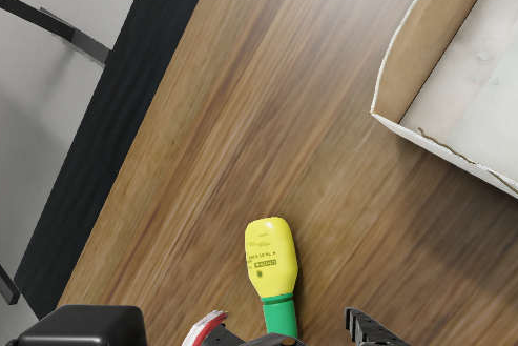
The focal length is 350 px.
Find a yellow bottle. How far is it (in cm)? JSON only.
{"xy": [266, 246], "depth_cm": 25.4}
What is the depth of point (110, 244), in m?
0.369
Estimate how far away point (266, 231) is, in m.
0.255
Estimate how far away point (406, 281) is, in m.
0.235
